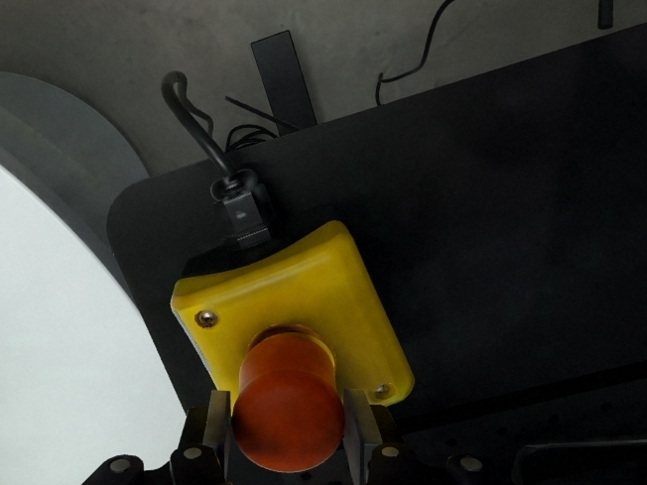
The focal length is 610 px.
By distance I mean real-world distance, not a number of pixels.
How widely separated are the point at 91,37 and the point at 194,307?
0.94 meters

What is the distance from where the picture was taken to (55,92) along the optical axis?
3.430 ft

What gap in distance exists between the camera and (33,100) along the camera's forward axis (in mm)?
1046

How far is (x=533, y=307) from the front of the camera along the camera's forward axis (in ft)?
1.00

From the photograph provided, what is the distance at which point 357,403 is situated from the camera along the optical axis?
0.20m

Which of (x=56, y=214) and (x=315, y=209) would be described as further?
(x=56, y=214)

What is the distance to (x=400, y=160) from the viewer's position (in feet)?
0.89

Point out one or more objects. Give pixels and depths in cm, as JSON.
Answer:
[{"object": "emergency stop button", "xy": [278, 398], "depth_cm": 19.1}]

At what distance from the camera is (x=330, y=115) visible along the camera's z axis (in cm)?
111.1

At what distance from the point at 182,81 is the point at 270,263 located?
0.509 feet

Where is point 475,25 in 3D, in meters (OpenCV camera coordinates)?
(0.253, -0.366, 1.074)

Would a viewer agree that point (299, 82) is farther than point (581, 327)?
Yes

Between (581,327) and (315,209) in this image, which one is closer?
(315,209)

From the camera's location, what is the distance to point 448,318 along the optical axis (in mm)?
303

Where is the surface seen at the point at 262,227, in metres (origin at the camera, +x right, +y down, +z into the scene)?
(-0.025, -0.006, 0.249)

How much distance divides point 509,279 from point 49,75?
3.222ft

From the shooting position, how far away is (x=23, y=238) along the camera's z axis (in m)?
0.42

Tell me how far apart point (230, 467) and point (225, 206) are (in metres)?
0.16
